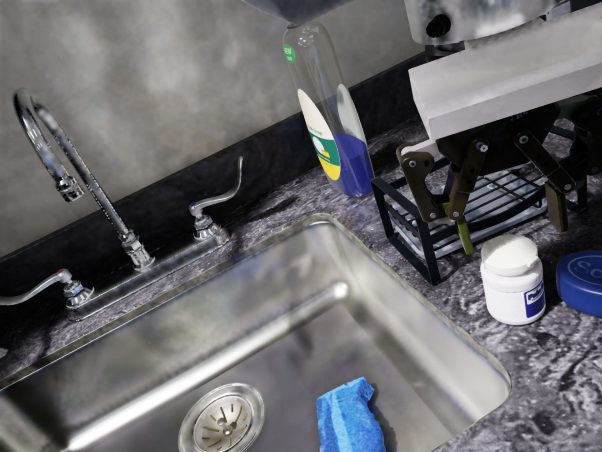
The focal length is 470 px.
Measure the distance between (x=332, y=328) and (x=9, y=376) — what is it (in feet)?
1.425

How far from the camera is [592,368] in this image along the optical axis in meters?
0.353

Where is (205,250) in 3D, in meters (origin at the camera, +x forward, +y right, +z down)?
(0.684, -0.140, 0.035)

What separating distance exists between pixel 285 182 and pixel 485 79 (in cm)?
58.4

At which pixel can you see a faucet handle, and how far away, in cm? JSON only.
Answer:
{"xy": [66, 276], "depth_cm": 64.1}

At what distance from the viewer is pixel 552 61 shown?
0.710 ft

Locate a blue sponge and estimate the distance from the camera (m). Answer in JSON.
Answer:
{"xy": [340, 423], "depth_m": 0.522}

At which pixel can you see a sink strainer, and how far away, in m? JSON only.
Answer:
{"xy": [220, 434], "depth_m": 0.632}

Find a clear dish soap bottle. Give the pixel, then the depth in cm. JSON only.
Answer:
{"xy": [337, 106], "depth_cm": 59.9}

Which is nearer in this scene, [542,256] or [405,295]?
[542,256]

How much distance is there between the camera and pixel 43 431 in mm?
653

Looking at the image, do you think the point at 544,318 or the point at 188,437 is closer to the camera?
the point at 544,318

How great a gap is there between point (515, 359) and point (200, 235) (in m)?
0.453

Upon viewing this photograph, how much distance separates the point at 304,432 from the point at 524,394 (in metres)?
0.293

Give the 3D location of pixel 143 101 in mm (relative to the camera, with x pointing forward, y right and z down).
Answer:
(682, -230, -182)

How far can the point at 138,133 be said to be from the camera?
0.696 m

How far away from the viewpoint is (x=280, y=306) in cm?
72.2

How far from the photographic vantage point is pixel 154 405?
2.227 feet

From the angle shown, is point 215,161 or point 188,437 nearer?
point 188,437

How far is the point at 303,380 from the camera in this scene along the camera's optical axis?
62.9 cm

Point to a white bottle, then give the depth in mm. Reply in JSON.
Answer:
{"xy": [520, 295], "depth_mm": 384}

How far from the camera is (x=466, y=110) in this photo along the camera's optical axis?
0.740 ft

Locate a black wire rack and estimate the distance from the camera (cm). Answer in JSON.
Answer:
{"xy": [423, 233], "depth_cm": 44.2}
